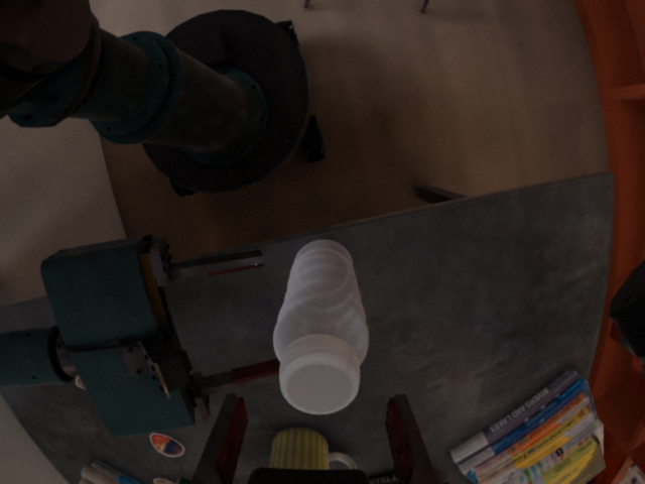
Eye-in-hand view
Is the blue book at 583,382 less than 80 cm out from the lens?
Yes.
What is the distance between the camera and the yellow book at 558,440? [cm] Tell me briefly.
About 32.8 cm from the camera.
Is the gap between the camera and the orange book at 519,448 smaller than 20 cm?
No.
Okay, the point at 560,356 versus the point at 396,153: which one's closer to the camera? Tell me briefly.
The point at 560,356, by the look of it.
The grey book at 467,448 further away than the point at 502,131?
No.
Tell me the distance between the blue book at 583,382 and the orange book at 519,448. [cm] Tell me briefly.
Approximately 13.7 cm.
